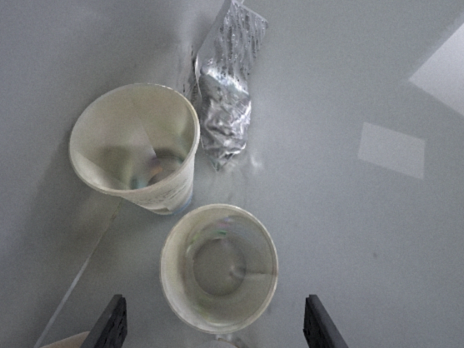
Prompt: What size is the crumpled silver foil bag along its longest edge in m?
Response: About 0.195 metres

